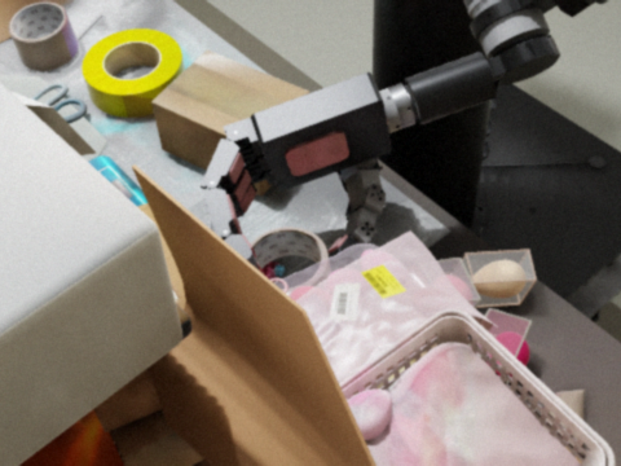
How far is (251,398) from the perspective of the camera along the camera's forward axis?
0.67m

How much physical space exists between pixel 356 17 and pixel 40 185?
6.752 ft

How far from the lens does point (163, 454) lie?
0.79 meters

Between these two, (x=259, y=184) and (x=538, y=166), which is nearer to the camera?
(x=259, y=184)

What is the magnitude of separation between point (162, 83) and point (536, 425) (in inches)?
26.67

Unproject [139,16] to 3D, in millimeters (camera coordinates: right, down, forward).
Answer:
(-255, -322, 1372)

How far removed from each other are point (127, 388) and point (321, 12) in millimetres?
1951

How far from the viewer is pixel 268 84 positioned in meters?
1.14

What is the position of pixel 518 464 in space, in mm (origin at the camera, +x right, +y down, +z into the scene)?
(166, 185, 749)

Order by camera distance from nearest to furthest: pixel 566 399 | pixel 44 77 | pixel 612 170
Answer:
pixel 566 399 → pixel 44 77 → pixel 612 170

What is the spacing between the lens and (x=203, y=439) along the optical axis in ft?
2.37

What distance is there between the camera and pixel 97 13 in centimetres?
138.0

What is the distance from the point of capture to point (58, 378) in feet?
1.82

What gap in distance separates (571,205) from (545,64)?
0.60 metres

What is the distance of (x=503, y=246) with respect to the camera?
148.6 cm

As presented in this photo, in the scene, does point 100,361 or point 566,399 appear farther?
point 566,399

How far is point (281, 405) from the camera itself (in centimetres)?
64.8
